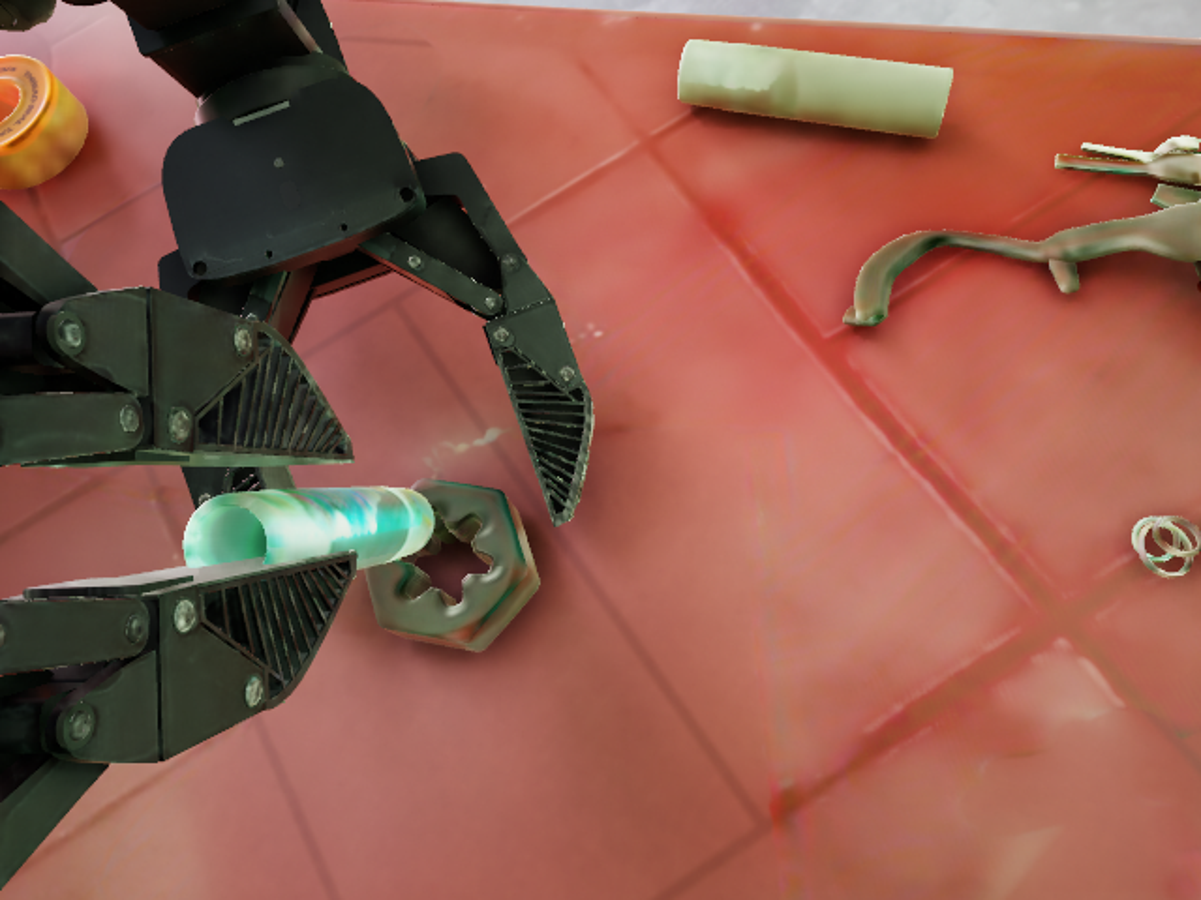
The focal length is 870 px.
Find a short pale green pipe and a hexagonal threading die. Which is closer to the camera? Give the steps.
Short pale green pipe: at (702, 75), depth ~ 35.3 cm
Hexagonal threading die: at (445, 623), depth ~ 28.4 cm
Comparison: 28.4 < 35.3
Answer: hexagonal threading die
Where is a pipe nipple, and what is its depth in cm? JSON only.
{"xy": [380, 525], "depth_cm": 21.3}
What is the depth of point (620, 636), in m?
0.30
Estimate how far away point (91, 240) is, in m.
0.39
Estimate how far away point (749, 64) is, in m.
0.35
